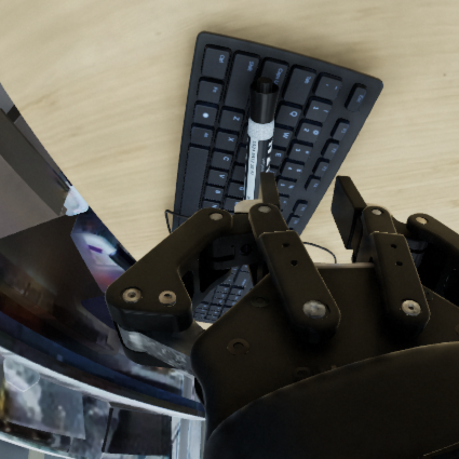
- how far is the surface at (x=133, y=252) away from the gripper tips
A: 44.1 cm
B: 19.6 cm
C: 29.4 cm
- C: 29.4 cm
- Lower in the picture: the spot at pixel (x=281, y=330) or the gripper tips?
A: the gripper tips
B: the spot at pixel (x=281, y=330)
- B: the spot at pixel (x=281, y=330)
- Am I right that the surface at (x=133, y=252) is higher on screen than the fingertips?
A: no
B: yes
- A: no
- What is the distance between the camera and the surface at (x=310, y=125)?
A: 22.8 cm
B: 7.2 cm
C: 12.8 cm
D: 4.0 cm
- A: 22.8 cm
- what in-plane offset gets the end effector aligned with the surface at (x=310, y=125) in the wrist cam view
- Right: 1.4 cm, up: 1.6 cm.
